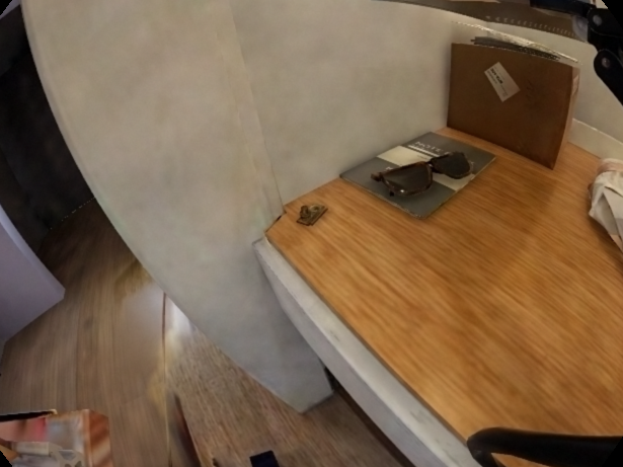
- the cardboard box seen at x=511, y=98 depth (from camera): 0.275 metres
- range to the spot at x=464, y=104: 0.357 metres
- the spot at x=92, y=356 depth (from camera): 0.943 metres
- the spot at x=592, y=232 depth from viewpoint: 0.173 metres
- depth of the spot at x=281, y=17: 0.187 metres
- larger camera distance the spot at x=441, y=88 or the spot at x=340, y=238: the spot at x=441, y=88
